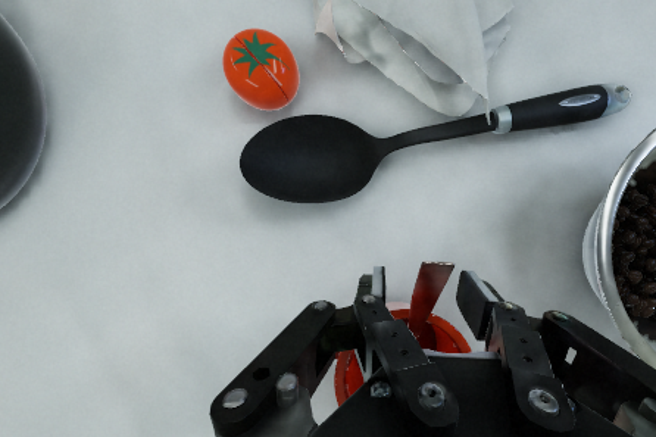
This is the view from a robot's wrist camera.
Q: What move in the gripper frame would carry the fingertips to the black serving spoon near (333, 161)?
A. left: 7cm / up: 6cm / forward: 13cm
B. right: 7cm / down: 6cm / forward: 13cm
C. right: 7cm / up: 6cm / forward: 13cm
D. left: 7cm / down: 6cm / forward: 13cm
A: A
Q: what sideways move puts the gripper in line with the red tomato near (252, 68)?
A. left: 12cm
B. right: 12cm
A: A
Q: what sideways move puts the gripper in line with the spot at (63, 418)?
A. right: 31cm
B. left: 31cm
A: B
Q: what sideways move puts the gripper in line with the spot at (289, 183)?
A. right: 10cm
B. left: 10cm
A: B
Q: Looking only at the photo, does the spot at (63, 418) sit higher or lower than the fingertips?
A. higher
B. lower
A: B
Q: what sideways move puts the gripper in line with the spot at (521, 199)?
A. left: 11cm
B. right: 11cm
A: B
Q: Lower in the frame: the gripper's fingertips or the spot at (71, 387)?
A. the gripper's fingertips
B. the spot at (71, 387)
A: B
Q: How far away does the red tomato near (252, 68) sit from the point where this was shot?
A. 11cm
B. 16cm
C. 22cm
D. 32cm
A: C
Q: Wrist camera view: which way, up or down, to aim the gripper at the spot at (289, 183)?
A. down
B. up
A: B
